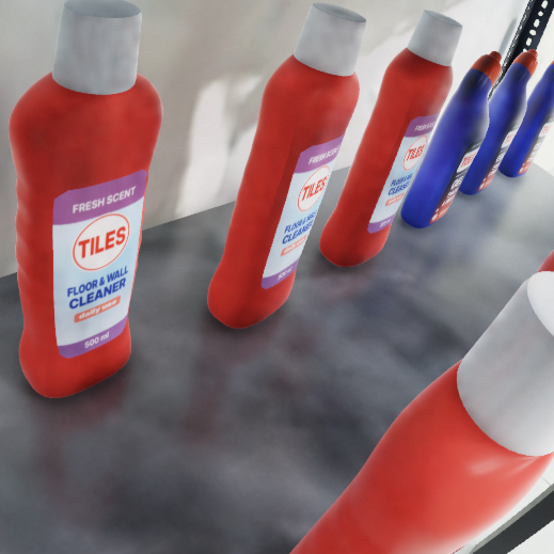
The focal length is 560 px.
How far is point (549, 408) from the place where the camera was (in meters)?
0.129

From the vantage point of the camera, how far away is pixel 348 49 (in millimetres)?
321

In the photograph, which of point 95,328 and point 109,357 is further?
point 109,357

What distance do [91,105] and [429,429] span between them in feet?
0.630

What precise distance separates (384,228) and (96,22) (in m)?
0.388

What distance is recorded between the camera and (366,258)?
0.558m

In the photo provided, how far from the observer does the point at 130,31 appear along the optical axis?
22.3cm

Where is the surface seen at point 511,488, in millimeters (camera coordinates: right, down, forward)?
(66, 59, 139)

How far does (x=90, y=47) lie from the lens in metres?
0.217

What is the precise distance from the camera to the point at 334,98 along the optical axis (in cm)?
33.4

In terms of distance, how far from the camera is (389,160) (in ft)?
1.551

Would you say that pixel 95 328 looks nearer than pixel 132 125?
No

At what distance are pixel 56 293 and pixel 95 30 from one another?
0.477 feet

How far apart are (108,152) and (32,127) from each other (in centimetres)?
4.0

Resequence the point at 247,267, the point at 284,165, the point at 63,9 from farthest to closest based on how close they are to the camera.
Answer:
the point at 247,267
the point at 284,165
the point at 63,9

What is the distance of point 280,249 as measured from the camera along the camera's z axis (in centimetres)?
40.6

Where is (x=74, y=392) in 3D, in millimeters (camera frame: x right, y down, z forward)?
(-137, 79, 356)

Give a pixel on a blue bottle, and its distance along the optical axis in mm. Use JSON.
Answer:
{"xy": [439, 168], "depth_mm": 590}
